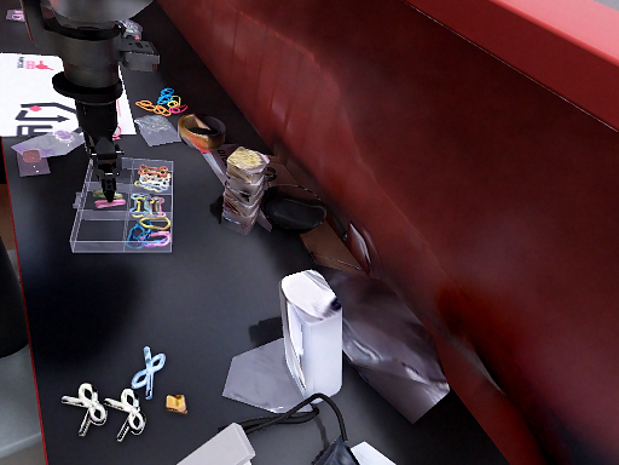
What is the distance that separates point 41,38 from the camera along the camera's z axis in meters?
0.438

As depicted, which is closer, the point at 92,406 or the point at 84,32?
the point at 92,406

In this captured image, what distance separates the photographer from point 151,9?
4.252ft

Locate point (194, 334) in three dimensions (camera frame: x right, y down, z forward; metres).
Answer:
(-0.154, 0.136, 0.528)

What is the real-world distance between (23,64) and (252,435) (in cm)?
92.8

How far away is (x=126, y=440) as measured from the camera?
1.389 feet

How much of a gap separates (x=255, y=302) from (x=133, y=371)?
18.5cm

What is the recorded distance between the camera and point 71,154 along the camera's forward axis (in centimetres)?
71.5

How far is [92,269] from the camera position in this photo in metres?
0.559

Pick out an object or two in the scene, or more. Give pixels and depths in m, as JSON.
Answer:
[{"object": "organizer box", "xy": [113, 223], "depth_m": 0.623}, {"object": "grey bag", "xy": [382, 355], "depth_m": 0.504}, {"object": "upright rounded box", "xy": [305, 350], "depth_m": 0.439}, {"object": "black dish", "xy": [284, 200], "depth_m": 0.749}]

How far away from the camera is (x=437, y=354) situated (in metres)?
0.465

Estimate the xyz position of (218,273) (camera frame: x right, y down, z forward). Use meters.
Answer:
(-0.141, 0.062, 0.609)

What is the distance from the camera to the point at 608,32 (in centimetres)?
28.3

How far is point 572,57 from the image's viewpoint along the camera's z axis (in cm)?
23.2

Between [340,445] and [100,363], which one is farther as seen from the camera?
[100,363]

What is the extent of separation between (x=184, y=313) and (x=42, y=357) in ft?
0.544

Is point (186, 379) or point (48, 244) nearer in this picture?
point (186, 379)

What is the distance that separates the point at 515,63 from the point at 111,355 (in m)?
0.509
